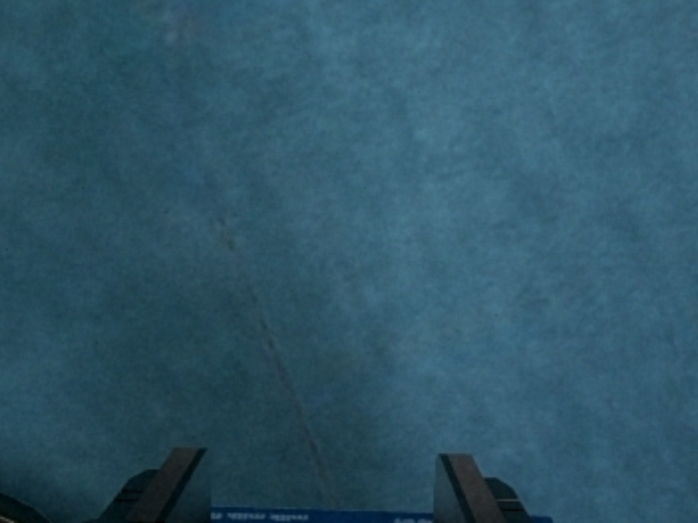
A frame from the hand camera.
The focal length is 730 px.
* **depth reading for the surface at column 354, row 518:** 157 mm
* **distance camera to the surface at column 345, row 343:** 272 mm
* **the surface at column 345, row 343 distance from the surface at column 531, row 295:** 71 mm
